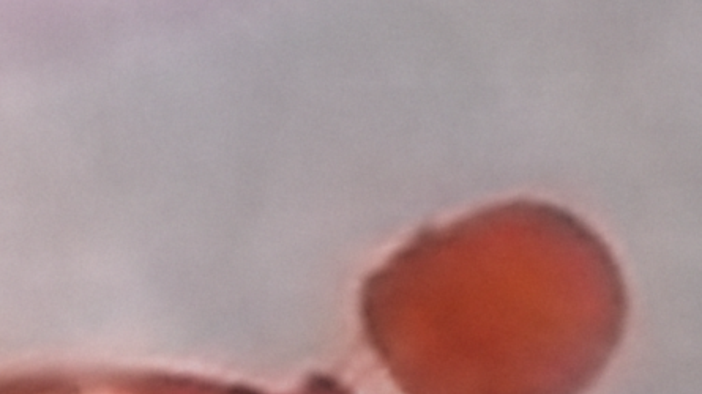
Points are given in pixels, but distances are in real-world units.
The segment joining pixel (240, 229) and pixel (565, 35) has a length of 3.5 centimetres.
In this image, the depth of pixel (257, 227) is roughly 10.8 centimetres.
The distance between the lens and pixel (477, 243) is 10.9 centimetres.
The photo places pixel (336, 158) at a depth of 10.8 centimetres.
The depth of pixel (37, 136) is 10.8 centimetres.
